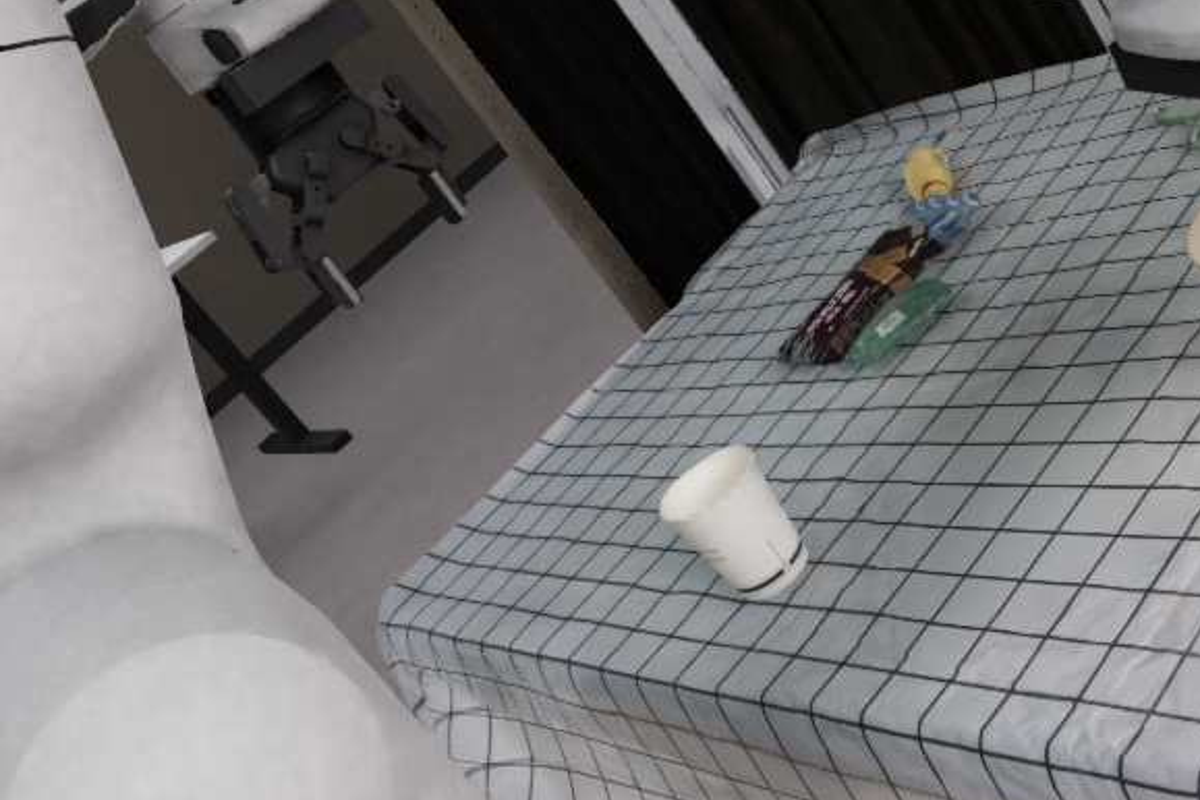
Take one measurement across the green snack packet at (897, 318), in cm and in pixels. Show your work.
Real size ≈ 9.7 cm
Opposite edges: (849, 362), (939, 280)
Apparent size = √((939 − 849)² + (362 − 280)²) = 122 px
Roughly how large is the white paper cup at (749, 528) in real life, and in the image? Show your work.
Real size ≈ 10.3 cm
Opposite edges: (690, 468), (797, 576)
Apparent size = √((797 − 690)² + (576 − 468)²) = 152 px
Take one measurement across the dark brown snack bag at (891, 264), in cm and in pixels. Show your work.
Real size ≈ 19.9 cm
Opposite edges: (799, 362), (958, 194)
Apparent size = √((958 − 799)² + (362 − 194)²) = 231 px
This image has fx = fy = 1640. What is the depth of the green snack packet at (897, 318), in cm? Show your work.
Depth = focal length × real size ÷ apparent size = 1640 × 9.7 ÷ 122 = 130.4 cm
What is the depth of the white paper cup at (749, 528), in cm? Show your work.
Depth = focal length × real size ÷ apparent size = 1640 × 10.3 ÷ 152 = 111.1 cm
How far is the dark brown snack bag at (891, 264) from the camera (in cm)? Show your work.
Depth = focal length × real size ÷ apparent size = 1640 × 19.9 ÷ 231 = 141.3 cm
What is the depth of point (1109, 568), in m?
0.886
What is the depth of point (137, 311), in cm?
45.7
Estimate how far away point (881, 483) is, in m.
1.115
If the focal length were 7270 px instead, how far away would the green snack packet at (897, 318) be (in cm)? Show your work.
Depth = focal length × real size ÷ apparent size = 7270 × 9.7 ÷ 122 = 578.0 cm
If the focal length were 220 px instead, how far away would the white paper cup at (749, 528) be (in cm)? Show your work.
Depth = focal length × real size ÷ apparent size = 220 × 10.3 ÷ 152 = 14.9 cm
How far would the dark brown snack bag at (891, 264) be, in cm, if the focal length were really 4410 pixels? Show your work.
Depth = focal length × real size ÷ apparent size = 4410 × 19.9 ÷ 231 = 379.9 cm
